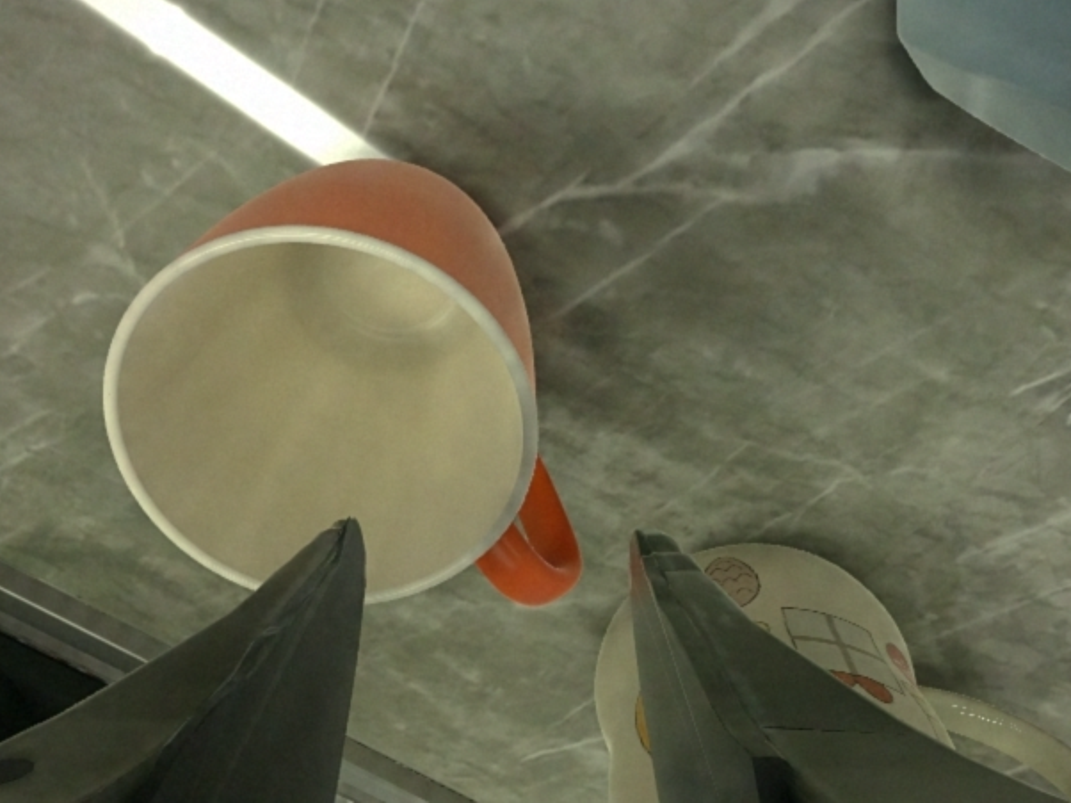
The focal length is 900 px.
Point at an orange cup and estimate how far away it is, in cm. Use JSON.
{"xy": [290, 383], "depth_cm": 24.3}
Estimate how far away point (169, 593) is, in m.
0.321
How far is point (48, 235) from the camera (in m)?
0.263
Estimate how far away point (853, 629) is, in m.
0.272
